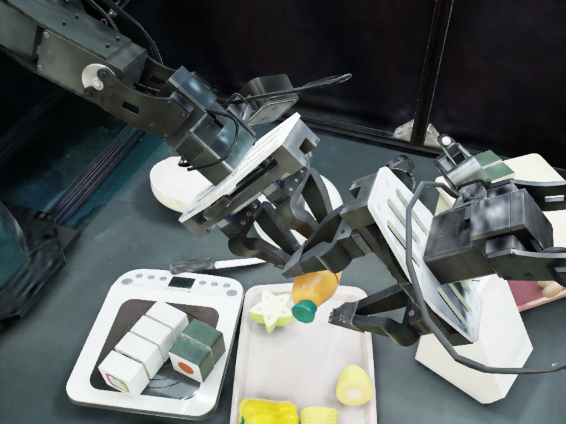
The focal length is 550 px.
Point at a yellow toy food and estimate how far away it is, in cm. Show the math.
Pixel: (349, 390)
Opposite edges: (354, 364), (354, 405)
Size in the image = 405 - 364 = 41 px
True size ≈ 4.1 cm
Depth = focal length × true size / size in the image = 550 × 4.1 / 41 = 55.0 cm
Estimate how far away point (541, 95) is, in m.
0.767
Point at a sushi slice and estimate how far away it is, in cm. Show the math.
Pixel: (197, 366)
Opposite edges: (171, 349), (212, 369)
Size in the image = √((212 - 171)² + (369 - 349)²) = 46 px
True size ≈ 4.8 cm
Depth = focal length × true size / size in the image = 550 × 4.8 / 46 = 57.4 cm
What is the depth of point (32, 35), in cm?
38.8
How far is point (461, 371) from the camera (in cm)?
58.1
